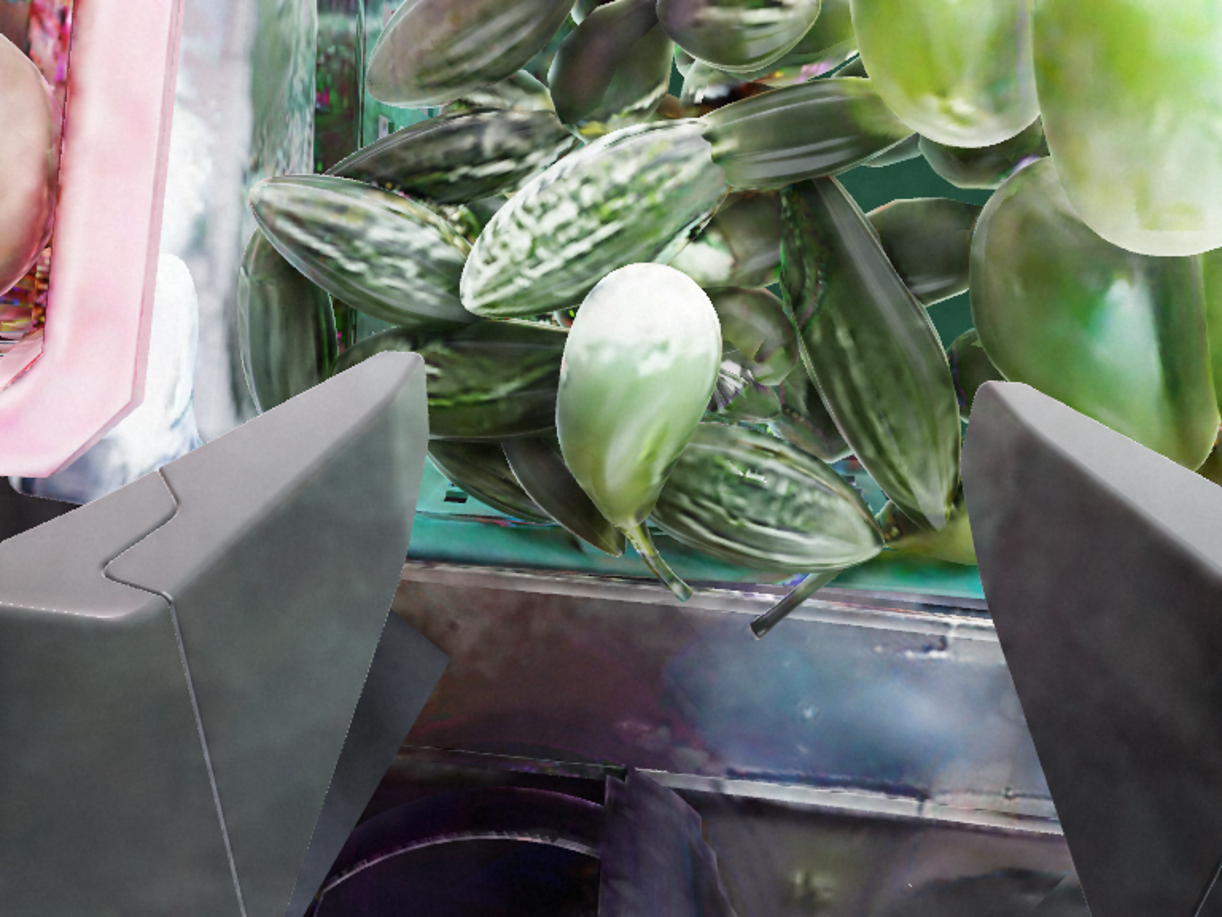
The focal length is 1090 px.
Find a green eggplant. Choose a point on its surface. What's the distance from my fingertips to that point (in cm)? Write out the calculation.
Where the fingertips would meet: pixel (695, 416), depth ≈ 11.2 cm
Green eggplant: pixel (649, 325), depth ≈ 25.7 cm
Forward = object depth - fingertip depth = 25.7 - 11.2 = 14.5 cm
Right of the fingertips ≈ 0.1 cm
Down from the fingertips ≈ -2.7 cm
Distance = √(forward² + right² + down²) = √(14.5² + 0.1² + (-2.7)²) = 14.7 cm
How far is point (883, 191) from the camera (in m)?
0.37
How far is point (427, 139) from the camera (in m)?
0.28
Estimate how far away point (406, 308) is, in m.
0.28
